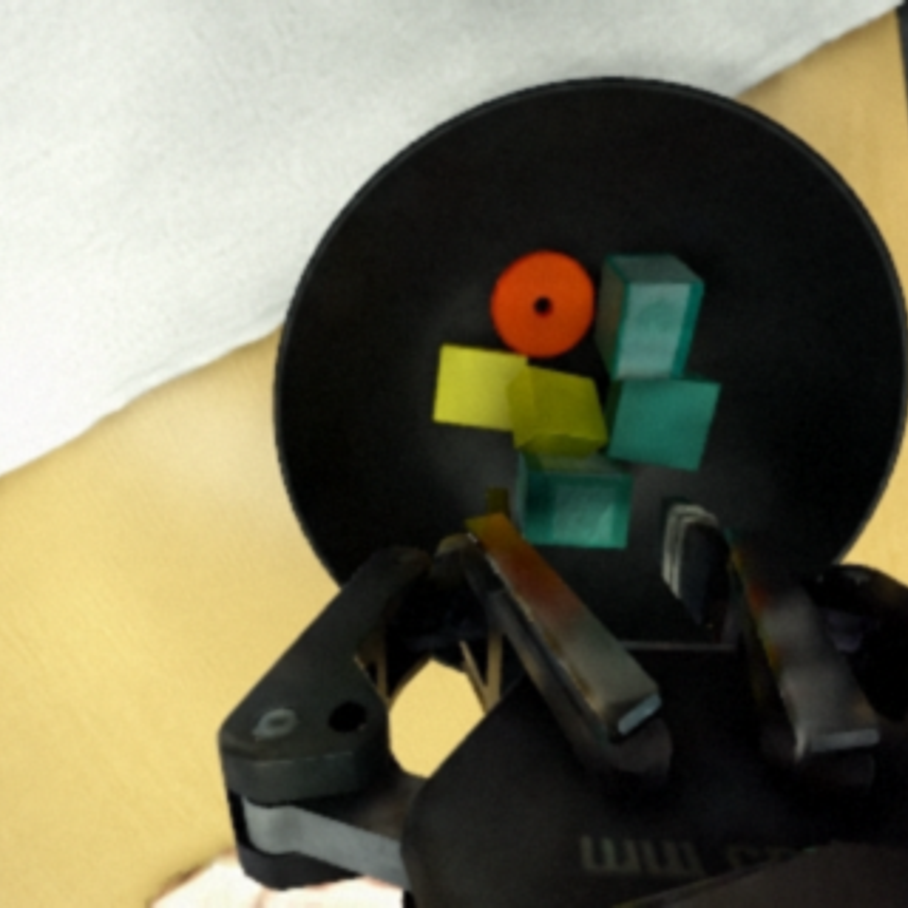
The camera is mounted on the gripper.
Pointing the fingers straight at the plain green block @ column 656, row 429 calls for a shift of 27 mm to the right and 25 mm up.
Aligning the TCP with the teal-green block @ column 654, row 339 requires a shift to the right.
To face the teal-green block @ column 654, row 339 head-on, the arm should shift in its camera frame up.
